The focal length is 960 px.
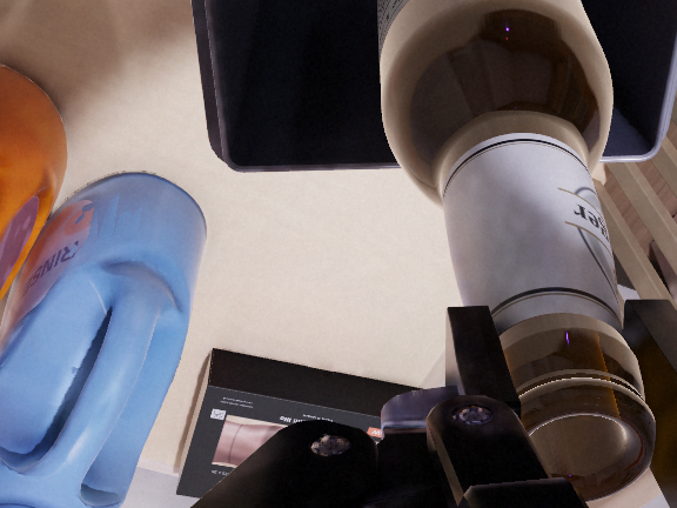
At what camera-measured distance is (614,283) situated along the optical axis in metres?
0.17

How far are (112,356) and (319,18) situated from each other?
28.5 cm

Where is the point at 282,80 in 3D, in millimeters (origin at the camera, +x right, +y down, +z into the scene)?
(-20, -63, 347)

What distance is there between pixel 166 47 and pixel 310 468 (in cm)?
58.7

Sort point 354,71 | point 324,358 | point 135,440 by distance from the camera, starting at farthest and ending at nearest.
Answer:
point 324,358
point 135,440
point 354,71

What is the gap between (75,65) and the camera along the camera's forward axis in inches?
26.40

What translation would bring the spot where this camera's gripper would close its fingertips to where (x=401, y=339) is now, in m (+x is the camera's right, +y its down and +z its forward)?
(0.017, 0.057, 0.661)

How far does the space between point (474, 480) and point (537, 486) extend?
10mm

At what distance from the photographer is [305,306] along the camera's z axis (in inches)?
31.70

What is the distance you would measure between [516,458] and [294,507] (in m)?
0.03

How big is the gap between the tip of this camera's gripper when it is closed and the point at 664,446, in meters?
0.03

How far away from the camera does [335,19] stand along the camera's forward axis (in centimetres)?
38.5

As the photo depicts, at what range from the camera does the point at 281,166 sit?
305 millimetres

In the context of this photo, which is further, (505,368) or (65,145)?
(65,145)

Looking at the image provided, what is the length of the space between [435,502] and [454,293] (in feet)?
2.25

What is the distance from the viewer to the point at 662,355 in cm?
14.2

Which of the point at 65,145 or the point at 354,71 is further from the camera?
the point at 65,145

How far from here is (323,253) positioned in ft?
2.53

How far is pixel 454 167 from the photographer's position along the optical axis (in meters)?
0.20

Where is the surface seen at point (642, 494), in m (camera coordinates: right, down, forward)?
(0.257, 0.204, 0.804)

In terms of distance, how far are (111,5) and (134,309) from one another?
206 mm

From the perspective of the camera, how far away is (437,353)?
84.0 cm

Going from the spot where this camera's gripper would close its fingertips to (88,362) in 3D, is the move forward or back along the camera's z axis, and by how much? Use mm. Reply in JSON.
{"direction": "forward", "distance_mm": 460}

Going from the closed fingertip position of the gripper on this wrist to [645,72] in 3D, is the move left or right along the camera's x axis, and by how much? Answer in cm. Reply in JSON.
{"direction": "right", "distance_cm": 6.1}

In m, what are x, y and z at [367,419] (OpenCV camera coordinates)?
(0.025, 0.141, 0.819)

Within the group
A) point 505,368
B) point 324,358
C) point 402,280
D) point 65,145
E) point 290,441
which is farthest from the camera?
point 324,358

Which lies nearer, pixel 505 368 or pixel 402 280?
pixel 505 368
